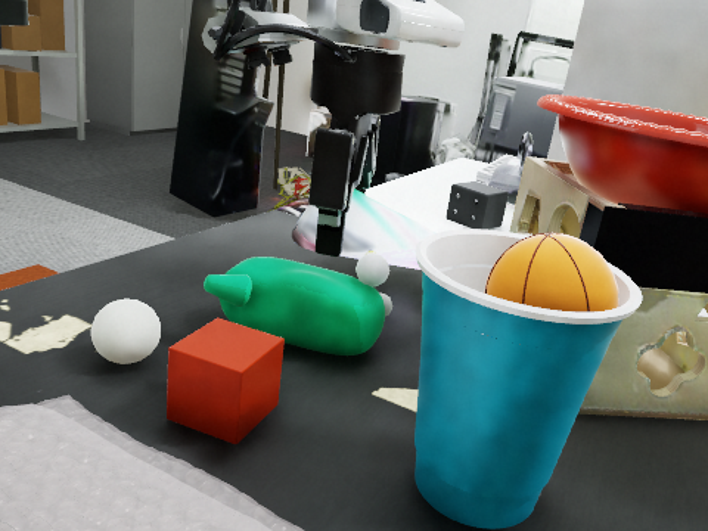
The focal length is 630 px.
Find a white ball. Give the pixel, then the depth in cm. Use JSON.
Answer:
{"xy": [121, 335], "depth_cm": 37.4}

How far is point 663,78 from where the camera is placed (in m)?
0.89

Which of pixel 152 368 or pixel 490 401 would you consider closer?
pixel 490 401

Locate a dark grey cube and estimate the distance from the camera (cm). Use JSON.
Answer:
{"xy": [466, 202], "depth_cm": 105.9}

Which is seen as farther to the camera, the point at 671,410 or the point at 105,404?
the point at 671,410

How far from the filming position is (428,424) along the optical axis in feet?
0.96

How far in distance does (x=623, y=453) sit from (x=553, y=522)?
0.287 ft

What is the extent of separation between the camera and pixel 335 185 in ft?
1.56

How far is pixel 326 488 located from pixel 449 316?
114 mm

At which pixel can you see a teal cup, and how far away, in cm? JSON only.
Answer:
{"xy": [471, 394], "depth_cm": 26.6}

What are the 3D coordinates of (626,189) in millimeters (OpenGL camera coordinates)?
(164, 46, -371)

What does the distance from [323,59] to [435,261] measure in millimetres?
249

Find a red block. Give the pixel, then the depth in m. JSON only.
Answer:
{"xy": [226, 397], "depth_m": 0.326}

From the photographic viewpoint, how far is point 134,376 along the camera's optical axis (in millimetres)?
383

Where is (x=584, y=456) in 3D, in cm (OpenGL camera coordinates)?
(13.4, -11.1, -35.8)

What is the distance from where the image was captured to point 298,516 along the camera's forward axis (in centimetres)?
29.2

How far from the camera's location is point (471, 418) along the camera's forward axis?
0.27 metres

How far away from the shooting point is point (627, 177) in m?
0.36

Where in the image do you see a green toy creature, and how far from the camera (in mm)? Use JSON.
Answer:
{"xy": [329, 323], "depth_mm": 416}

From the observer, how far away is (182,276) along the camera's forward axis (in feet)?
1.73

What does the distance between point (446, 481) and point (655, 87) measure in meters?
0.81
